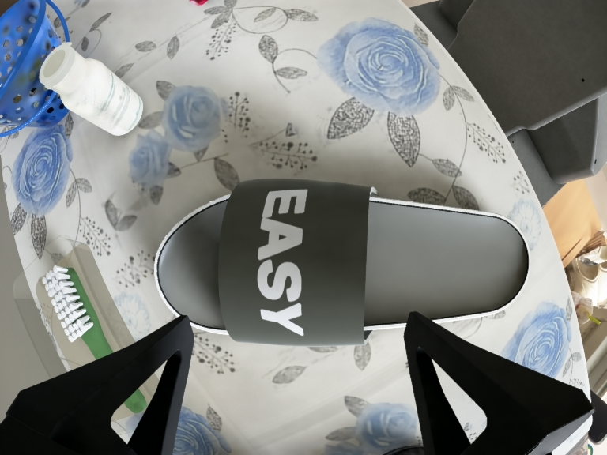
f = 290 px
Input: To get my fingers lined up with the white bottle at column 103, row 106, which way and how far do I move sideways?
A) right by 14.7 cm
B) left by 14.7 cm
Output: B)
Input: How far off is point column 539, row 89 from the fingertips in each gripper direction?
A) right by 29.0 cm, then down by 13.3 cm, then forward by 21.0 cm
B) right by 29.0 cm, then up by 13.3 cm, then forward by 21.0 cm
C) left by 29.0 cm, then up by 13.3 cm, then forward by 21.0 cm
D) left by 29.0 cm, then down by 13.3 cm, then forward by 21.0 cm
Output: B)
Input: Along the gripper's axis, how far is the white bottle at column 103, row 106 ahead of the jaws?
A) 10.8 cm
B) 19.8 cm
C) 67.2 cm
D) 36.5 cm
Output: A)
Input: Please report the left/right offset of the green scrub brush at column 63, row 286 from the gripper.
A) right by 20.3 cm
B) left by 20.3 cm
Output: B)
